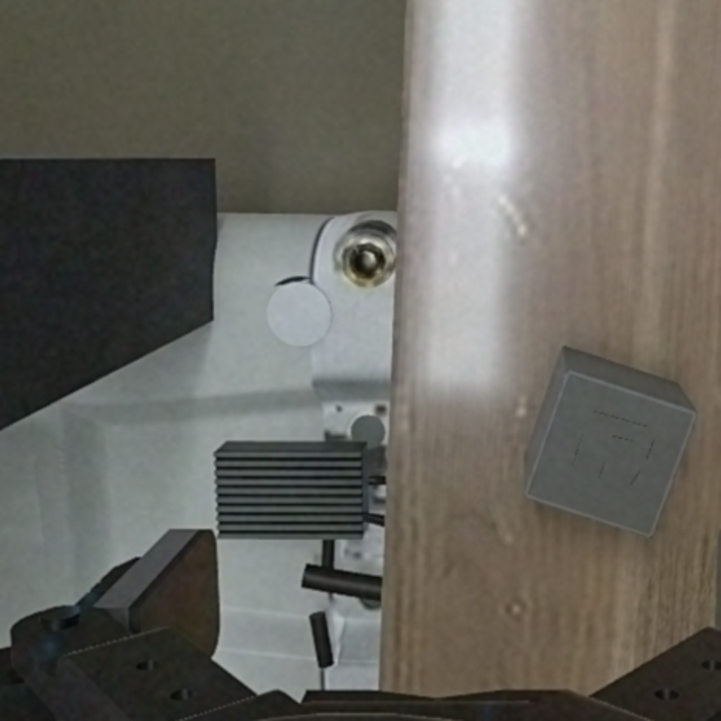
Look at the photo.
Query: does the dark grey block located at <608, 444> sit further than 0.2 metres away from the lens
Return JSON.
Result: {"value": true}
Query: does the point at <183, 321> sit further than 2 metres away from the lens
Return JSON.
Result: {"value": false}
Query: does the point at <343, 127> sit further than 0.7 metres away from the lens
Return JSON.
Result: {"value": true}
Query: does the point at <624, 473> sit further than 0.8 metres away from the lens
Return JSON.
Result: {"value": false}
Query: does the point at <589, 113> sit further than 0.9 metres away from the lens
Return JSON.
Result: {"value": false}
